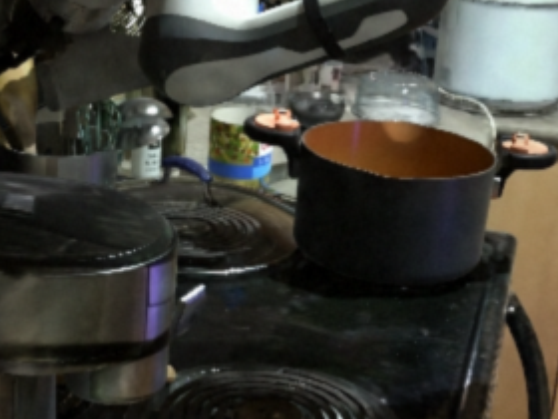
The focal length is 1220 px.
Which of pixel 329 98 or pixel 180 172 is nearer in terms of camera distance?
pixel 180 172

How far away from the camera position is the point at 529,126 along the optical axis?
2.29 metres

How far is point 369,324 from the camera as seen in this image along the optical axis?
127.7 centimetres

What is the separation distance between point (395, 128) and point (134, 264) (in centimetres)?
86.4

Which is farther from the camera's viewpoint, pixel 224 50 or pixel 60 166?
pixel 60 166

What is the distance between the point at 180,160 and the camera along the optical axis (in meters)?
1.46

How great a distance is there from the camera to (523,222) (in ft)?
7.63

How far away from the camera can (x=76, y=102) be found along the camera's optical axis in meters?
1.07

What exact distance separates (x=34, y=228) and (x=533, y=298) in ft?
5.86

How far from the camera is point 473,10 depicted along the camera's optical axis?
7.587ft

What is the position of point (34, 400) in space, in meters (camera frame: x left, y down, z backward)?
(0.155, 0.121, -0.769)

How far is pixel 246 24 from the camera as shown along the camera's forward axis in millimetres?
976

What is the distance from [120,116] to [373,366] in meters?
0.34

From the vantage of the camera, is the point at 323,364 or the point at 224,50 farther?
the point at 323,364

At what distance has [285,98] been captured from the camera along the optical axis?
234.2cm

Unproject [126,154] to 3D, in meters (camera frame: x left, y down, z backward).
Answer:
(0.243, -0.087, -1.936)

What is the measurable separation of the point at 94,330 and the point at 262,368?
48.5 centimetres

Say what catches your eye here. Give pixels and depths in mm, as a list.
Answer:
- dark pot (359, 176): 1311 mm
